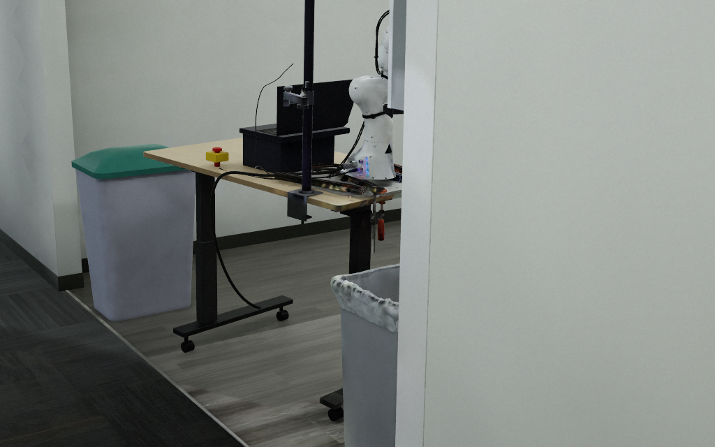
Input: Figure out whether pixel x=556, y=202 or the bin at x=151, y=197 is nearer the camera.
Output: pixel x=556, y=202
Input: From where this photo was taken, how far away is pixel x=707, y=272, in m? Number only.
Output: 1.71
Input: Range to pixel x=197, y=385, in m? Number only.
Output: 3.95
Input: Can you tell how far pixel x=672, y=427 is from the camera, in m? Number only.
Output: 1.83
Input: distance from camera to pixel x=551, y=38, in m? Number only.
Output: 1.95
